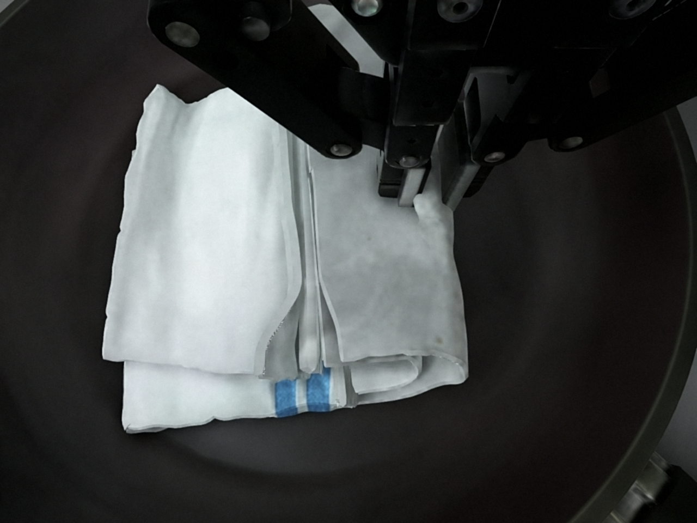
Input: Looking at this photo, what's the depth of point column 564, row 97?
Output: Approx. 9.2 centimetres
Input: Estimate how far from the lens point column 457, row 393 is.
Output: Approx. 20.0 centimetres
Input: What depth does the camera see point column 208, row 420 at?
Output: Approx. 19.2 centimetres
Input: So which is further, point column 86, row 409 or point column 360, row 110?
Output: Point column 86, row 409
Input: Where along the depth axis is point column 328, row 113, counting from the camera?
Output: Approx. 10.2 centimetres
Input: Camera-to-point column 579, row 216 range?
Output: Approx. 21.0 centimetres
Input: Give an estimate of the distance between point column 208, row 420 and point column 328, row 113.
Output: Approx. 14.5 centimetres
